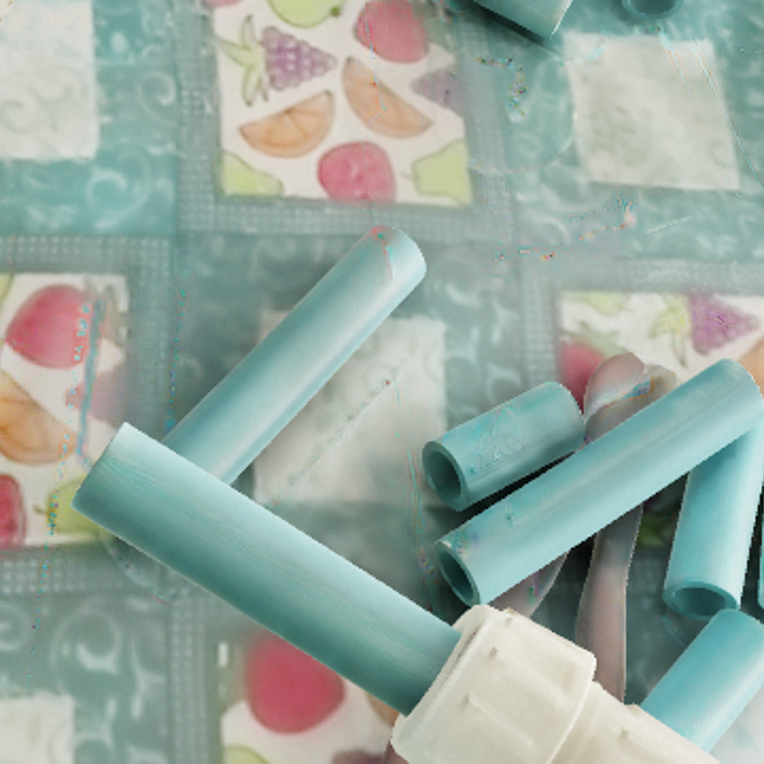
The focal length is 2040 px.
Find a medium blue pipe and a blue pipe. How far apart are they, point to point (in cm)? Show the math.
Medium blue pipe: pixel (315, 325), depth ≈ 56.3 cm
Blue pipe: pixel (671, 444), depth ≈ 55.5 cm
Difference in the image plane ≈ 10.2 cm
Depth difference = 56.3 - 55.5 = 0.8 cm
Straight-line distance = √(difference in the image plane² + depth difference²) = √(10.2² + 0.8²) = 10.2 cm
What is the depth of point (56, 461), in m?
0.549
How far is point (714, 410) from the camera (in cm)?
56.0
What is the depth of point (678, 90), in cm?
66.7
